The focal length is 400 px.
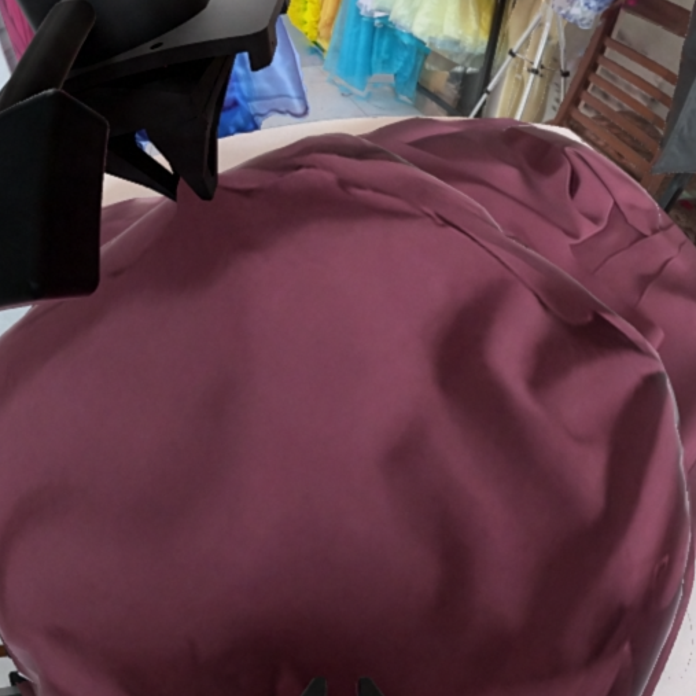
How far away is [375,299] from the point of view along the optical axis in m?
0.160

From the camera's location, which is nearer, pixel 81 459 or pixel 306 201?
pixel 81 459

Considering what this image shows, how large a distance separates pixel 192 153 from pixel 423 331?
110mm

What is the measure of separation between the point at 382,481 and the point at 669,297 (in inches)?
10.52

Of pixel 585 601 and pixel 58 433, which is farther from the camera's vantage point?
pixel 58 433

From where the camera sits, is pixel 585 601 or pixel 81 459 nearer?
pixel 585 601

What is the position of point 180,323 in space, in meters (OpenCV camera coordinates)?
(-0.067, -0.012, 0.153)

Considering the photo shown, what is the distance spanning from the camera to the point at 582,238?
0.258 m

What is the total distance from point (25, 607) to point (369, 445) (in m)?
0.139

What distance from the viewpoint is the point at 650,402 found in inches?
5.36

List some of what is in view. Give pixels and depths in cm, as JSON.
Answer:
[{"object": "tripod", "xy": [544, 6], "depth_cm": 89.4}]

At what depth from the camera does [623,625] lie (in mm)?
87

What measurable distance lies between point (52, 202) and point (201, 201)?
130 millimetres

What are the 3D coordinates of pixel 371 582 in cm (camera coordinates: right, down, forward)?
(0.7, 6.8, 10.3)

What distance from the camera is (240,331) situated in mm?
152

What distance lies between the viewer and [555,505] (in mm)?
114

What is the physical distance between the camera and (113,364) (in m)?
0.139

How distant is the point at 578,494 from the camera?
0.376ft
